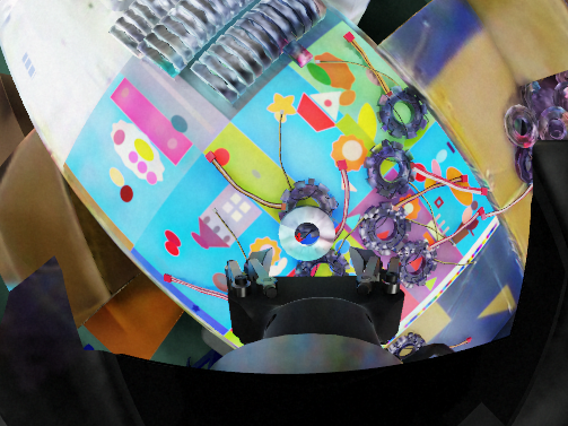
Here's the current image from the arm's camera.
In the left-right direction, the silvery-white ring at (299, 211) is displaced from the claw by 1.1 cm to the left.
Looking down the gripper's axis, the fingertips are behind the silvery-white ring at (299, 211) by 2.8 cm.
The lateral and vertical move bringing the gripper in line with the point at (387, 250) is 9.2 cm to the right and 1.7 cm down.
